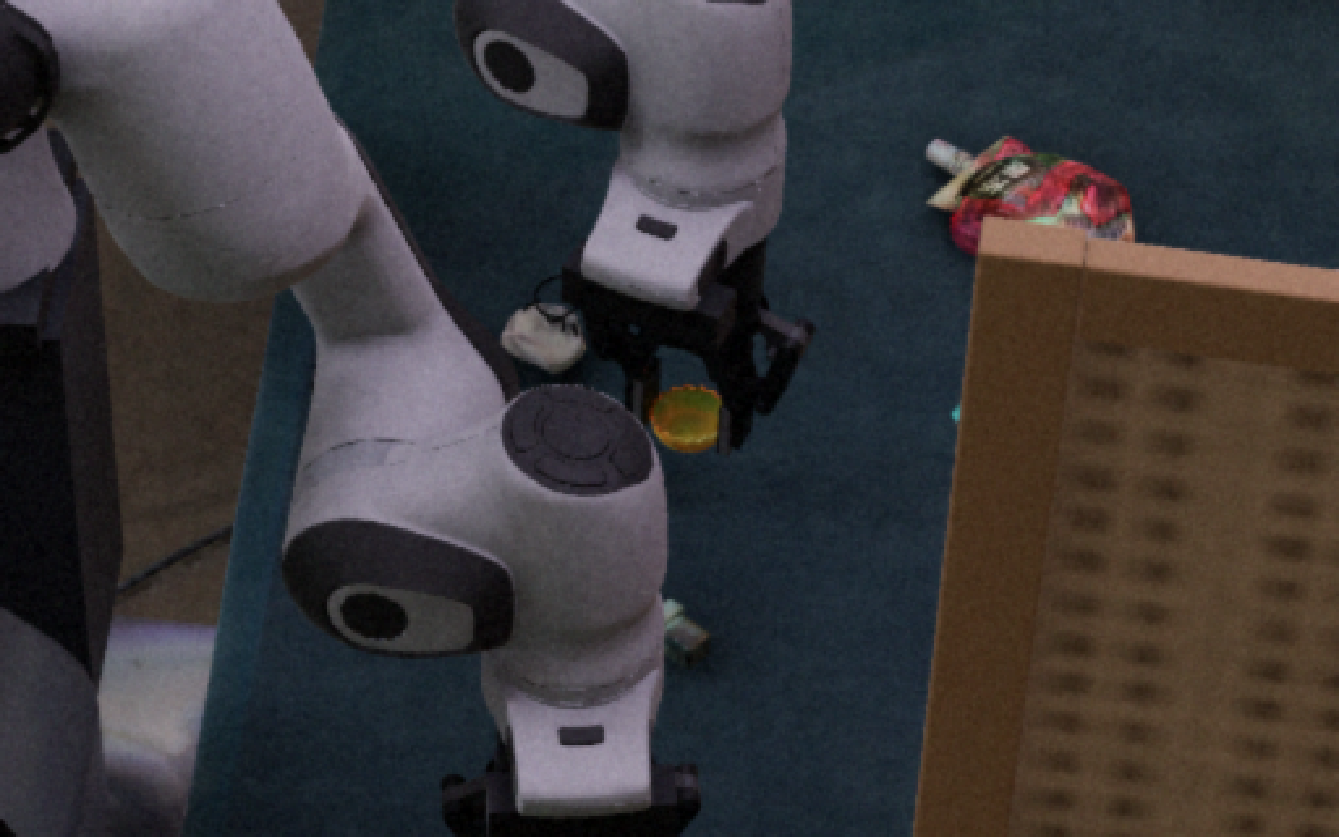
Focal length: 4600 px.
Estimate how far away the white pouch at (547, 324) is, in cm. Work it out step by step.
True size ≈ 4.6 cm
Opposite edges: (525, 306), (583, 354)
Size in pixels = sqrt((583 - 525)^2 + (354 - 306)^2) = 75 px
Depth = focal length * true size / size in pixels = 4600 * 4.6 / 75 = 282.1 cm
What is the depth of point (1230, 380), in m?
1.371
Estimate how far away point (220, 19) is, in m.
1.920
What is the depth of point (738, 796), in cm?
247.4
